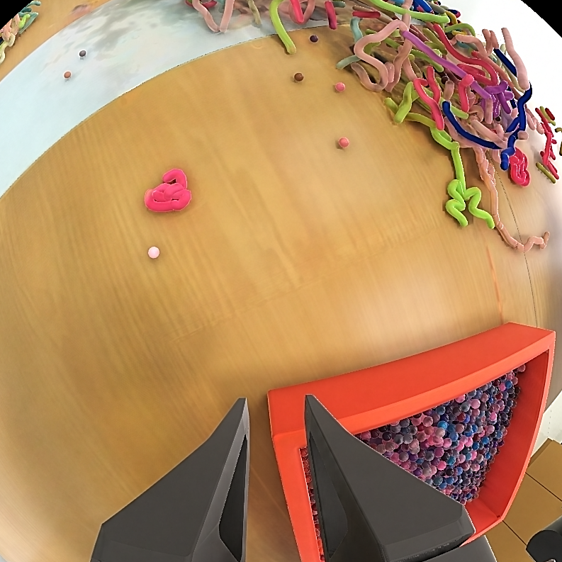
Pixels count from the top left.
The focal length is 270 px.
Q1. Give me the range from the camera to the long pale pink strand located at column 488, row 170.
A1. Around 7.1 in.

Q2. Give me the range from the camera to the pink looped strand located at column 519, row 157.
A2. Around 7.0 in.

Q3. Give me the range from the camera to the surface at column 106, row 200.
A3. Around 6.2 in.

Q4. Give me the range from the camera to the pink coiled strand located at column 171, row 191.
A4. Around 6.1 in.

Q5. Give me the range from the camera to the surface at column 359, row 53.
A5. Around 5.8 in.

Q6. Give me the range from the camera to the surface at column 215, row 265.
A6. Around 6.5 in.

